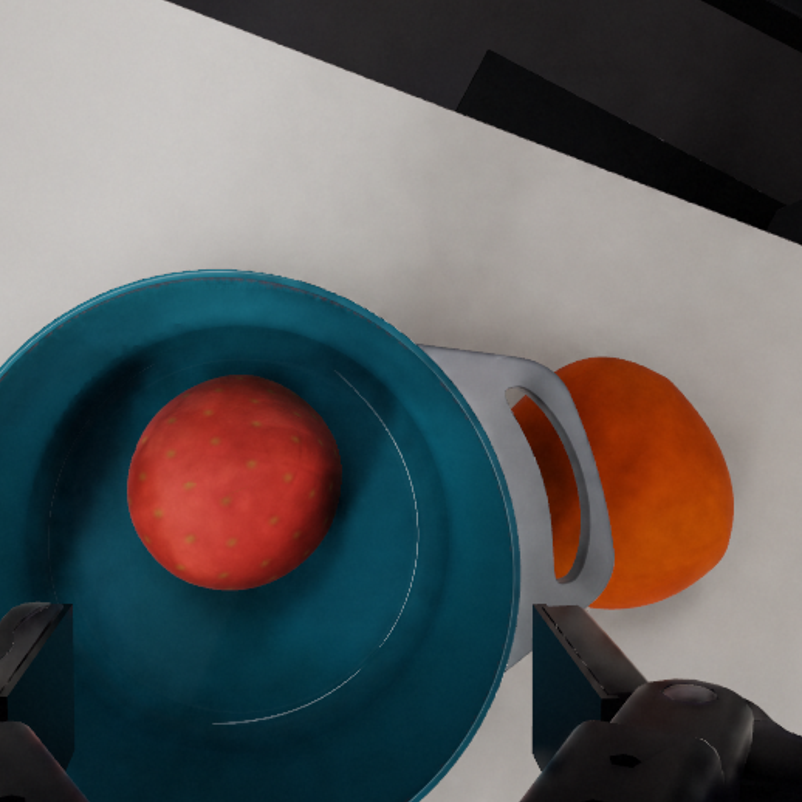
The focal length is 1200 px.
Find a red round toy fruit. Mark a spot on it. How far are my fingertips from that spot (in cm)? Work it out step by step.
Where the fingertips would meet: at (301, 657), depth ≈ 17.2 cm
Red round toy fruit: at (260, 454), depth ≈ 25.5 cm
Forward = object depth − fingertip depth = 25.5 − 17.2 = 8.3 cm
Right of the fingertips ≈ -0.8 cm
Down from the fingertips ≈ -2.5 cm
Total distance = √(forward² + right² + down²) = √(8.3² + (-0.8)² + (-2.5)²) = 8.7 cm
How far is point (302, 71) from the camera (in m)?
0.31
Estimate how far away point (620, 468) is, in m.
0.26
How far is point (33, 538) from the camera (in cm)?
29.9
